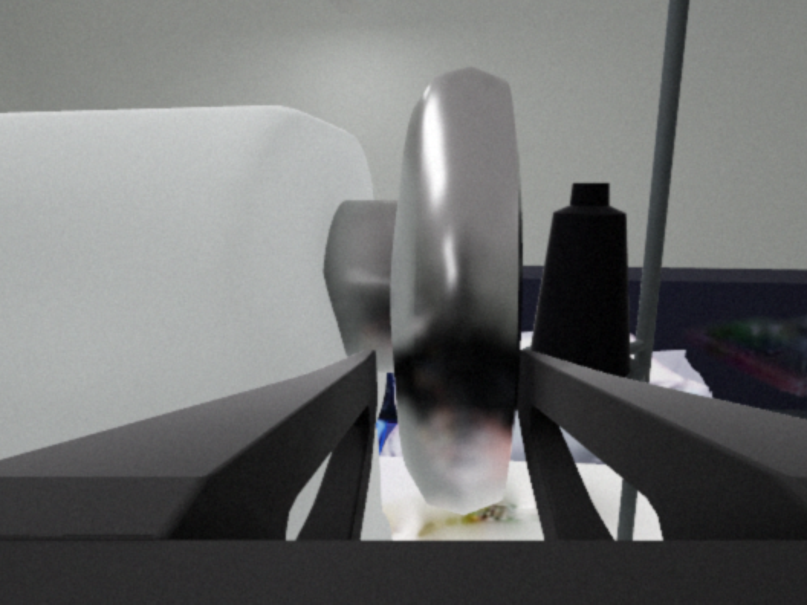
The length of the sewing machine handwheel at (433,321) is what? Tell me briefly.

Approximately 3.8 in.

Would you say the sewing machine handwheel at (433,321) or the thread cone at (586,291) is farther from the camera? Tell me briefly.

The thread cone.

